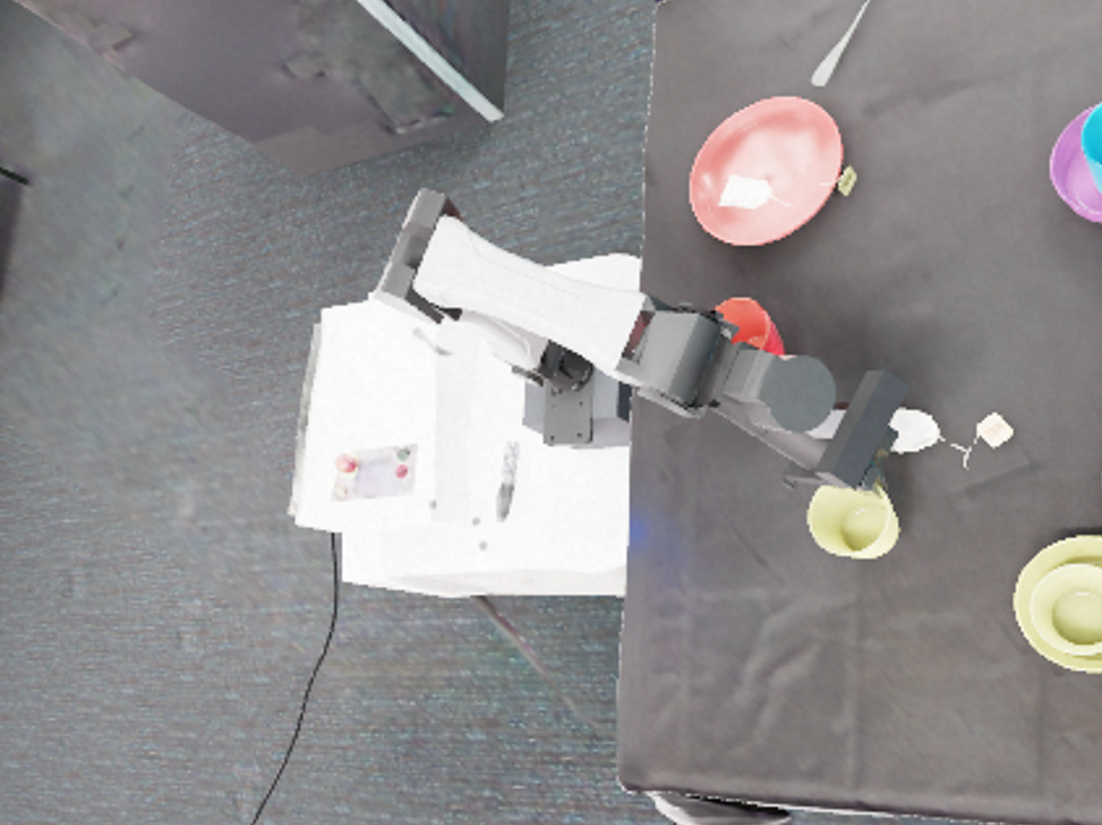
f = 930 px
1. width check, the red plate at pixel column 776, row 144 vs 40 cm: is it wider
nope
